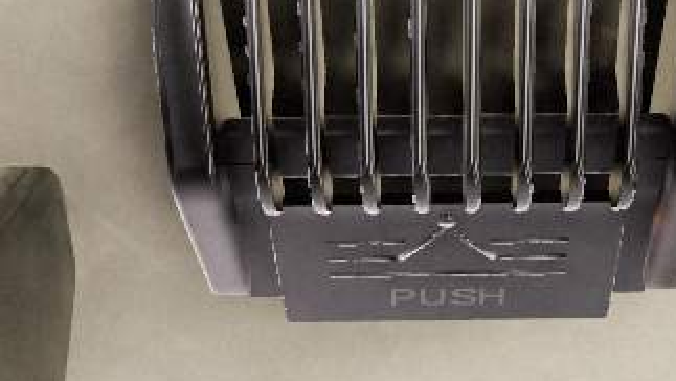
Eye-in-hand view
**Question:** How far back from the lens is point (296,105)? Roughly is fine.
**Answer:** Approximately 13 cm.

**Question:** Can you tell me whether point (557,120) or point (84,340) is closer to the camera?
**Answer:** That would be point (557,120).

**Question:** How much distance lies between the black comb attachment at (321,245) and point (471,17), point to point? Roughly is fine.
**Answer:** It comes to 3 cm.

